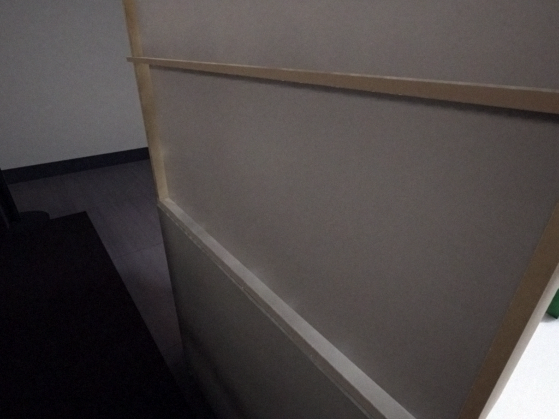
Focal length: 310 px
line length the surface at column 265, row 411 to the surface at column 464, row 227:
43.9 cm.
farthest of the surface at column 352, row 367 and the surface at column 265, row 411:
The surface at column 265, row 411.
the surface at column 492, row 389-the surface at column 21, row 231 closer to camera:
The surface at column 492, row 389.
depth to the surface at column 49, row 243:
147.4 cm.
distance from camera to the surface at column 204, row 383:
75.7 cm.
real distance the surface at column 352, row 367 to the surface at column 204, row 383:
57.7 cm.
